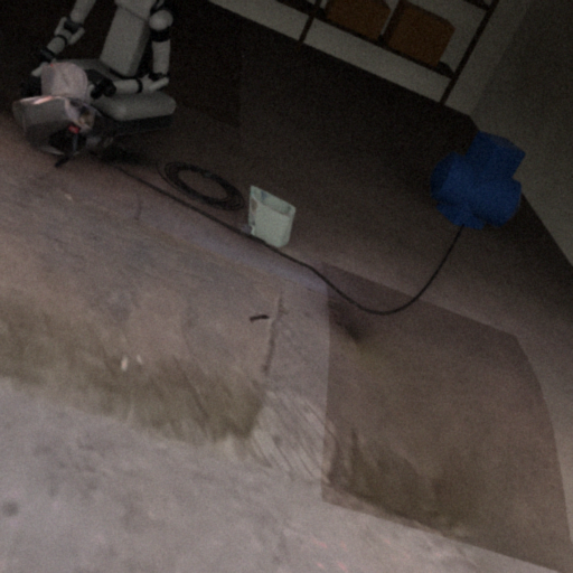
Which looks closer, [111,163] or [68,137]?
[68,137]

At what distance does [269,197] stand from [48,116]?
1006 mm

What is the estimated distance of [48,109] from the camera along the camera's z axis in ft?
11.90

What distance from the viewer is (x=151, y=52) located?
4482 millimetres

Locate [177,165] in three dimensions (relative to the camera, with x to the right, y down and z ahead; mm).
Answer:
(-509, -566, 4371)

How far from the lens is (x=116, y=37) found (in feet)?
14.13

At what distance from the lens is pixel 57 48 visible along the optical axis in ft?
13.73

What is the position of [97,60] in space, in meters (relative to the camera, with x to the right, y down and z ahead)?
(-0.921, -1.101, 4.576)

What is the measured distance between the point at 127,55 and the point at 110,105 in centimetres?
27.1

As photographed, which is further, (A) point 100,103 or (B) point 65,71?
(A) point 100,103

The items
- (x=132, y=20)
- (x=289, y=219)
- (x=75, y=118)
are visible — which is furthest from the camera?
(x=132, y=20)

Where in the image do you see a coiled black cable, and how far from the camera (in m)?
(227,185), 4.433 m

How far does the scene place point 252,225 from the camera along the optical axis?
403.6cm

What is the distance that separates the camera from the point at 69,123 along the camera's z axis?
3.65m

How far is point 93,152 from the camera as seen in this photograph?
4.06 metres

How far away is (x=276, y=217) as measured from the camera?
13.062ft

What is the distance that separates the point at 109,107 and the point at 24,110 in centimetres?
61.2

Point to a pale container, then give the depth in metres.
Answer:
(273, 212), 3.970 metres

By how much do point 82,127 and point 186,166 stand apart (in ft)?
2.65
